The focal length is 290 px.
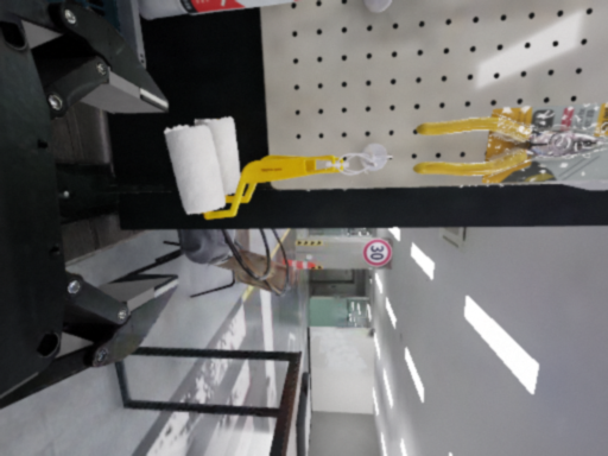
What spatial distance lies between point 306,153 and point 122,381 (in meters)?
1.633

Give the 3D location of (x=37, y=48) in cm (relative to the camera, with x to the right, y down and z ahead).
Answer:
(-9.3, -6.3, 10.0)

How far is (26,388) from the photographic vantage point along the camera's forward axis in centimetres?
7.9

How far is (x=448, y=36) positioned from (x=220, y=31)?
11.65 inches

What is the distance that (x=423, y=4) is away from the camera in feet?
1.047

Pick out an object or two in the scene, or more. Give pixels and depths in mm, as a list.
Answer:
- yellow handled pliers (511, 149): 271 mm
- yellow handled paint roller (202, 182): 272 mm

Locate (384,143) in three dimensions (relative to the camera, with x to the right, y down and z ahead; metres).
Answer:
(0.100, -0.106, 0.358)

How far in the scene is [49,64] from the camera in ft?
0.312

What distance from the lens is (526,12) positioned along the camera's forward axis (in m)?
0.312

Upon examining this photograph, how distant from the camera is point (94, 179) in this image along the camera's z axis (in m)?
0.410

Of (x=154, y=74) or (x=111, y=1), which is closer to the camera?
(x=111, y=1)

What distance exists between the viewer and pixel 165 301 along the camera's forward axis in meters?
0.139

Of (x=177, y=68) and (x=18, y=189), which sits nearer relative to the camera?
(x=18, y=189)

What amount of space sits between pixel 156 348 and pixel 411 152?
4.890 ft

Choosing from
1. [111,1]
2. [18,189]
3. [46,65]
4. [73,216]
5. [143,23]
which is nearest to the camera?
[18,189]

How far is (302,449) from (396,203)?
1.101m

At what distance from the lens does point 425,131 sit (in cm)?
27.0

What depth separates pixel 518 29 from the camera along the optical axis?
12.47 inches
